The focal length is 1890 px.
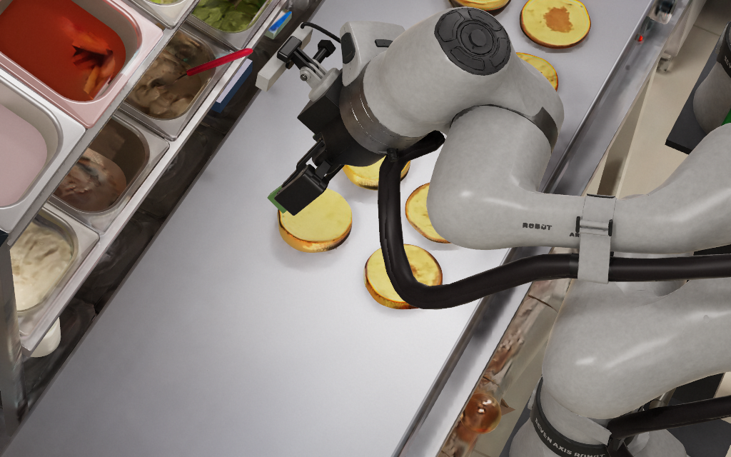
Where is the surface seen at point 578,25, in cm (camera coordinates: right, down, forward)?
(29.2, -27.8, 259.3)

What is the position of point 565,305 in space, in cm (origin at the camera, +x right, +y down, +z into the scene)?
(20.1, 7.8, 189.8)

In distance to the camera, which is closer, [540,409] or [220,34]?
[540,409]

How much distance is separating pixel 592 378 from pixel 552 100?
287 mm

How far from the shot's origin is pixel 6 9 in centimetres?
210.2

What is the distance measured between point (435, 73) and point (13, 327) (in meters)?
0.65

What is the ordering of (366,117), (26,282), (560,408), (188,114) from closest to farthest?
(366,117)
(560,408)
(26,282)
(188,114)

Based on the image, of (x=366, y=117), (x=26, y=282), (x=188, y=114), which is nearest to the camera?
(x=366, y=117)

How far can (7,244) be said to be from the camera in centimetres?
195.6

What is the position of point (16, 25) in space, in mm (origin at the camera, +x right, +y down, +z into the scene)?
(-387, -225, 2099)

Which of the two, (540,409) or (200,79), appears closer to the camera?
(540,409)

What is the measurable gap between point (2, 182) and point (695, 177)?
767 millimetres

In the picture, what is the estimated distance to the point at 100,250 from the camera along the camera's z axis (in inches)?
87.03

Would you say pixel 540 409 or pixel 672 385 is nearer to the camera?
pixel 672 385

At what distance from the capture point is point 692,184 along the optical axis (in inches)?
64.67

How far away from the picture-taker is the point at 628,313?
184.6cm

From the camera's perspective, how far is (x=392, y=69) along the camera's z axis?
5.584 feet

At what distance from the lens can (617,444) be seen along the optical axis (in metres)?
2.01

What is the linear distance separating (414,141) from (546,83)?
5.34 inches

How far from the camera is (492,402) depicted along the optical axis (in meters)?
3.08

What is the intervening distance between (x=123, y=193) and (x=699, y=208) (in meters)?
0.84

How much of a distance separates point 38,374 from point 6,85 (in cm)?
43.2

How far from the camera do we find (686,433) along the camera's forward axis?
7.339 feet
